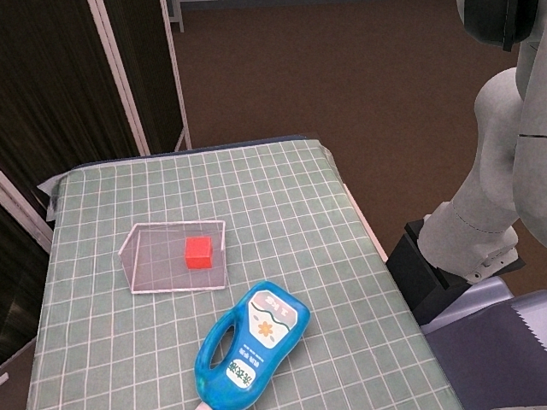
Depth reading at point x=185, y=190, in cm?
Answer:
I'd say 84.8 cm.
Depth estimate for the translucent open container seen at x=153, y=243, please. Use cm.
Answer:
About 74.1 cm.
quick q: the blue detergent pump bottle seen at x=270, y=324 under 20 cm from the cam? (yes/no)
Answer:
no
